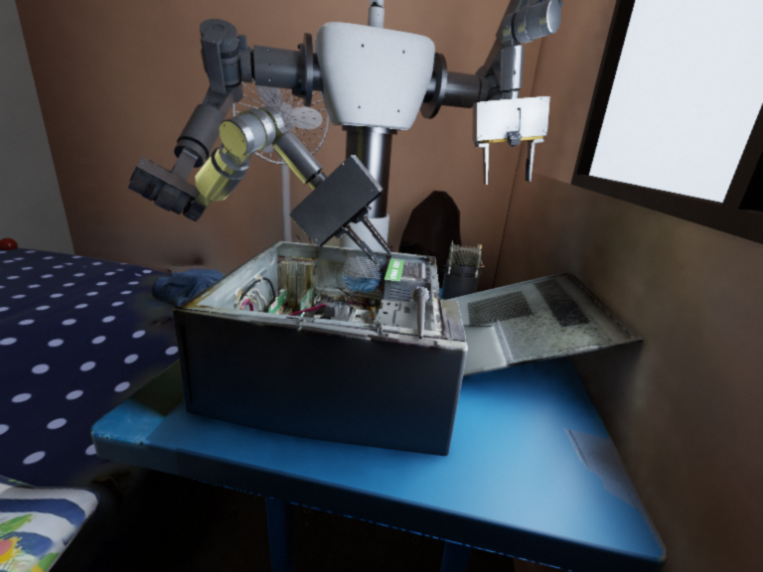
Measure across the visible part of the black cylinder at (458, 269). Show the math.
Physical size ≈ 10.8 cm
Edge pixels: (442, 269), (481, 271)
Size in pixels = √((481 - 442)² + (271 - 269)²) = 39 px
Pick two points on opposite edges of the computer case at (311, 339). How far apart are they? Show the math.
Physical size ≈ 38.7 cm
Edge pixels: (174, 323), (465, 359)
Size in pixels = √((465 - 174)² + (359 - 323)²) = 293 px
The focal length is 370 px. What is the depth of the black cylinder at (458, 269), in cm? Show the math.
Distance from the camera = focal length · physical size / size in pixels = 370 · 10.8 / 39 = 102.5 cm
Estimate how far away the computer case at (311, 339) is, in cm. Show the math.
Distance from the camera = focal length · physical size / size in pixels = 370 · 38.7 / 293 = 48.9 cm
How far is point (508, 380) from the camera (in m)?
0.696
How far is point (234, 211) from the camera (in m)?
2.198
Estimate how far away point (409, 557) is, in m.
1.059
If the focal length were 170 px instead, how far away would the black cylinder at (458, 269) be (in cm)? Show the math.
Distance from the camera = focal length · physical size / size in pixels = 170 · 10.8 / 39 = 47.1 cm
